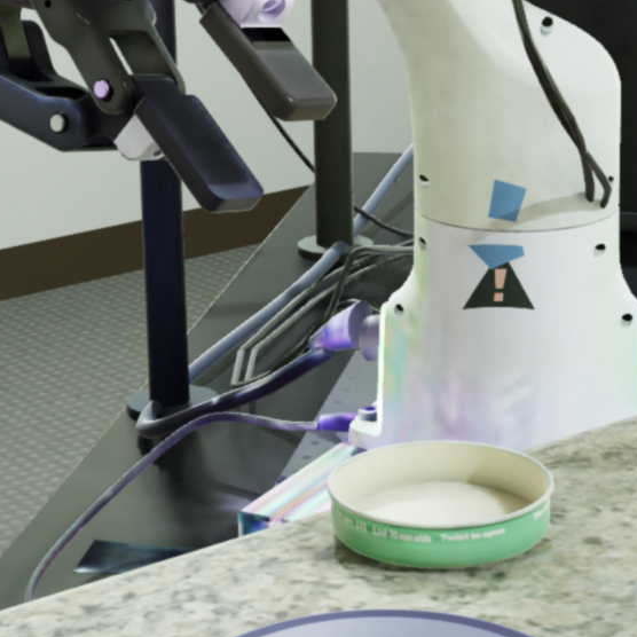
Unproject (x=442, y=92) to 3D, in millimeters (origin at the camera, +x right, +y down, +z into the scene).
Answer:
(64, -117, 1160)

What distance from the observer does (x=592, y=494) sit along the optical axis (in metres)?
0.766

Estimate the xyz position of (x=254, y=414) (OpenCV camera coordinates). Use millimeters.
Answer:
(-43, 64, 1513)

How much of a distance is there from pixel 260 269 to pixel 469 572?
3.754 ft

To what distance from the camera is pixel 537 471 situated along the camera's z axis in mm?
747

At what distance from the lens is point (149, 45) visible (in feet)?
2.057

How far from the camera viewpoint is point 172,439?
1303 millimetres

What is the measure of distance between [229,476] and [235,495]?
0.033 metres

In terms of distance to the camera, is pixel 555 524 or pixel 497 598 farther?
pixel 555 524

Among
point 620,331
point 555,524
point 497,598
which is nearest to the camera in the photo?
point 497,598

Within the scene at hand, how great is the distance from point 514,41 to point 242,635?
587mm

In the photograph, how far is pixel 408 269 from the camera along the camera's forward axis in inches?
72.11

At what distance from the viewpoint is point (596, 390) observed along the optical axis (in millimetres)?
1200

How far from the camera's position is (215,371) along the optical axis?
1599 millimetres

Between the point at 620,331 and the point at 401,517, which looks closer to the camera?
the point at 401,517

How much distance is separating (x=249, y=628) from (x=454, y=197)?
1.748 feet

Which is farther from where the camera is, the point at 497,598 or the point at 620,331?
the point at 620,331

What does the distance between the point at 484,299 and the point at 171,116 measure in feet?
1.941

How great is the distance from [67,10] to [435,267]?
0.605 metres

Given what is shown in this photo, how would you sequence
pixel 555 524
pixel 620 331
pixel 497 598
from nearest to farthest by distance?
pixel 497 598
pixel 555 524
pixel 620 331

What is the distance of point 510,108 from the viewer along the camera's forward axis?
3.762 feet

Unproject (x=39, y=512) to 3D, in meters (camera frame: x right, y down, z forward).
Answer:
(-0.168, 0.117, 1.356)

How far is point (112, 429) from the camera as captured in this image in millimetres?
1492
